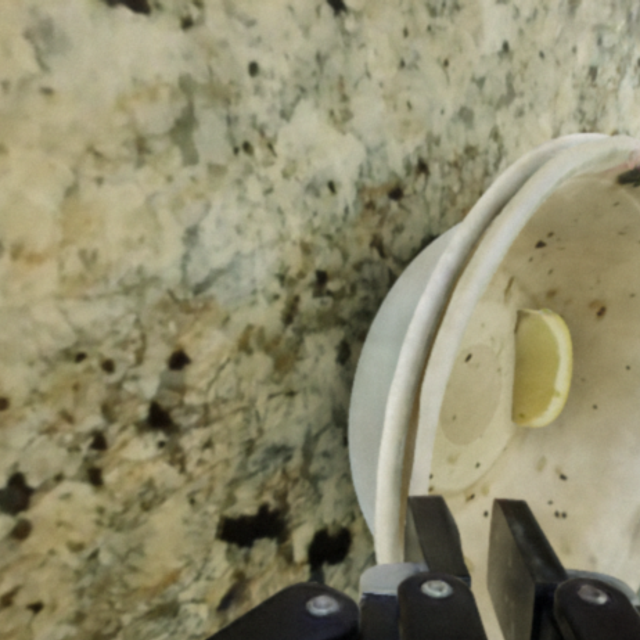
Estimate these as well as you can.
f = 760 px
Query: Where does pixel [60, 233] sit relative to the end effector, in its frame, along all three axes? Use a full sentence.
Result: I can touch pixel [60, 233] with my fingertips by moving 10.0 cm to the left, 6.4 cm up and 4.5 cm forward.
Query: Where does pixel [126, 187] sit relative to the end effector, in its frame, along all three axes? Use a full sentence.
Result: I can touch pixel [126, 187] with my fingertips by moving 8.5 cm to the left, 7.5 cm up and 5.8 cm forward.
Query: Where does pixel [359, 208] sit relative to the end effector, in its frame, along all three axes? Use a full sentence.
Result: I can touch pixel [359, 208] with my fingertips by moving 1.9 cm to the left, 6.8 cm up and 12.0 cm forward.
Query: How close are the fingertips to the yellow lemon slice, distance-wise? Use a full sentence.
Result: From the fingertips, the distance to the yellow lemon slice comes to 17.8 cm.
